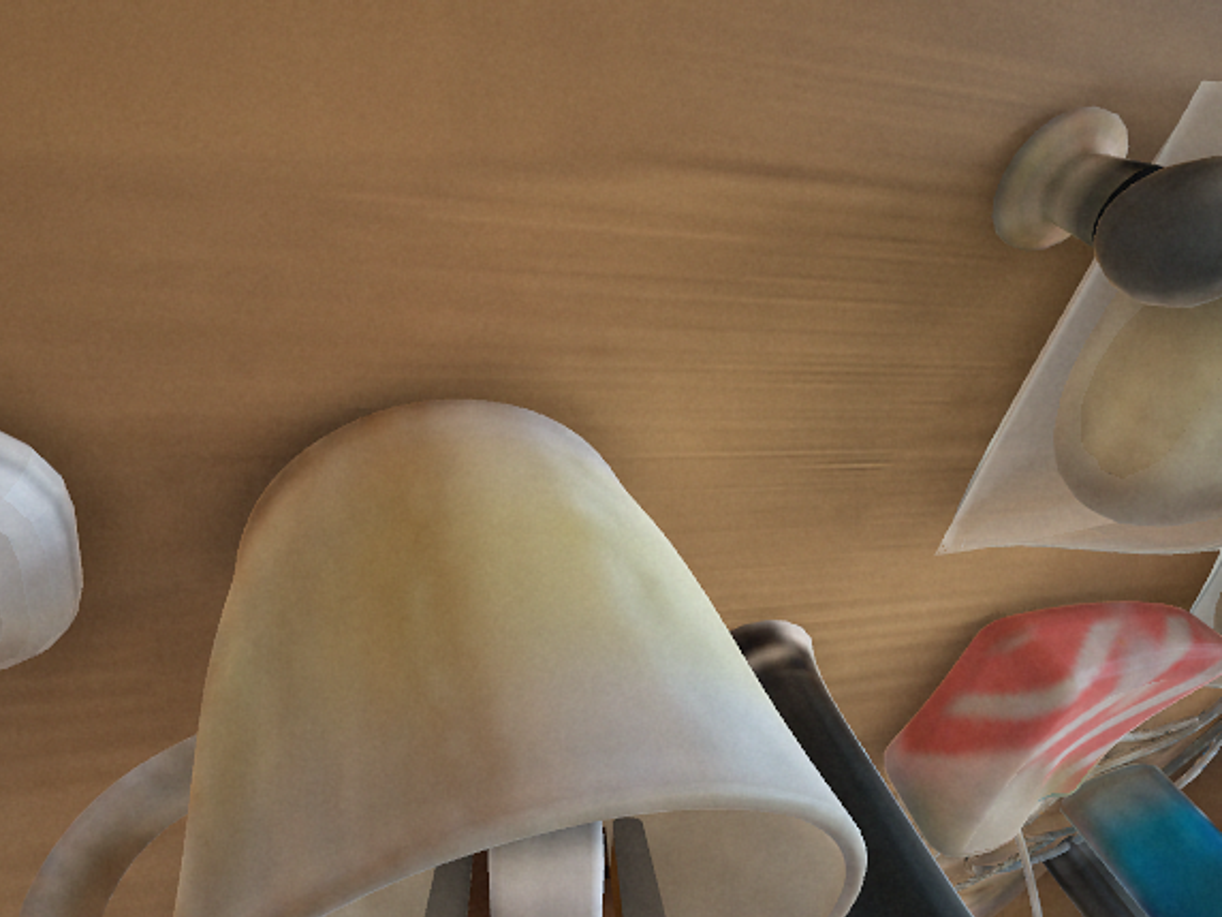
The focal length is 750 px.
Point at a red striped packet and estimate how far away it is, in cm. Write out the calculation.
Location: (994, 764)
Edges: (906, 807), (1163, 602)
Apparent span = sqrt((1163 - 906)^2 + (807 - 602)^2) = 329 px
Physical span ≈ 10.2 cm
Distance from the camera = focal length * physical span / apparent span = 750 * 10.2 / 329 = 23.3 cm
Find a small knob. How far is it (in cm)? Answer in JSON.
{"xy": [1062, 189], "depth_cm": 12.7}
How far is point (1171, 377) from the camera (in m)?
0.13
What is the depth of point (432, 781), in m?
0.07
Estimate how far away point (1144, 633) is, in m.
0.23
